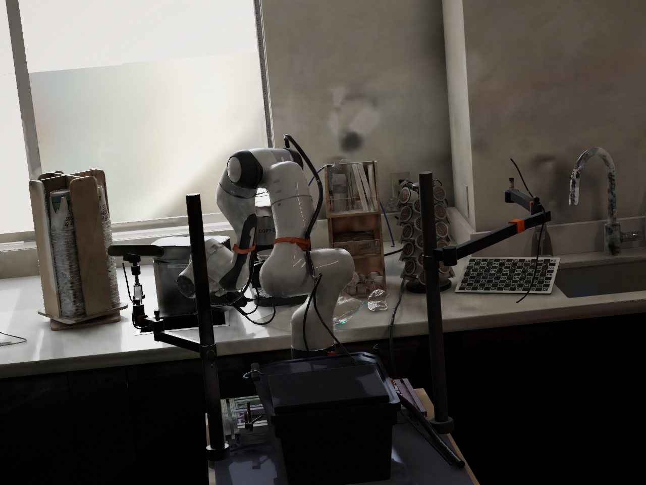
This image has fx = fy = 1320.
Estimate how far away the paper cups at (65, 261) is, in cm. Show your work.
True size: about 34.9 cm
Edges: (59, 206), (73, 317)
Size in pixels = sqrt((73 - 59)^2 + (317 - 206)^2) = 112 px
Distance = focal length * true size / size in pixels = 1320 * 34.9 / 112 = 411.3 cm
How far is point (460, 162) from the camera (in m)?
4.629
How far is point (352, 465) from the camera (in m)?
3.010
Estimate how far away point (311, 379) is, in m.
3.109
